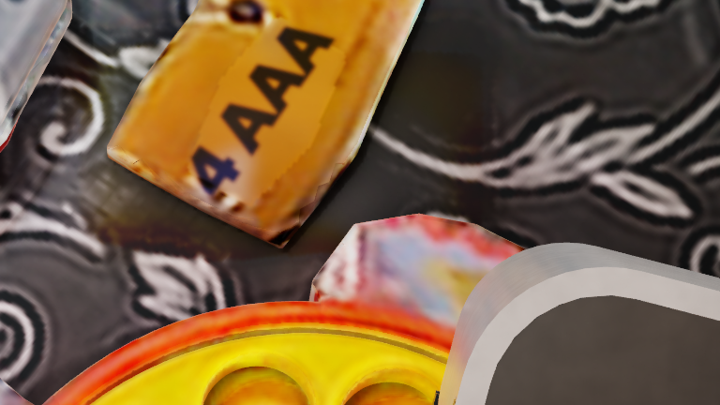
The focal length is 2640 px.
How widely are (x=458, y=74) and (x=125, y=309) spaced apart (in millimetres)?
88

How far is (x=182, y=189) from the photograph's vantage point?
21.48 inches

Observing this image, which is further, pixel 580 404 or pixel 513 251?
pixel 513 251

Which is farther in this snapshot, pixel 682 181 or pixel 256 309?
pixel 682 181

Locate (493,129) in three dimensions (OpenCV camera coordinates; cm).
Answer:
(2.8, -1.5, 56.0)

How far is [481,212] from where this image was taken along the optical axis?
55.5cm

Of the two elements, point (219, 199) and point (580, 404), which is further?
point (219, 199)

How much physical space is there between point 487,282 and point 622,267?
0.068 meters

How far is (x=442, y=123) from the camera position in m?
0.560

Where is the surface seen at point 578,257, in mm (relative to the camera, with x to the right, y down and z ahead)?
(30, 8, 365)

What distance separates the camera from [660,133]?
1.845 feet

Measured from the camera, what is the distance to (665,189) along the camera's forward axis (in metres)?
0.559

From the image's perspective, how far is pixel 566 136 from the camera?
1.840ft

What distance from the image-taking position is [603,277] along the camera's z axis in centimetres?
33.3

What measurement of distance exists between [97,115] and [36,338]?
0.050 meters

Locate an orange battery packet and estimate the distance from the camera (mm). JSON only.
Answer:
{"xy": [257, 167], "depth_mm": 546}

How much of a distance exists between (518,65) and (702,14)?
42 mm

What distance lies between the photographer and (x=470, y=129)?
560 millimetres
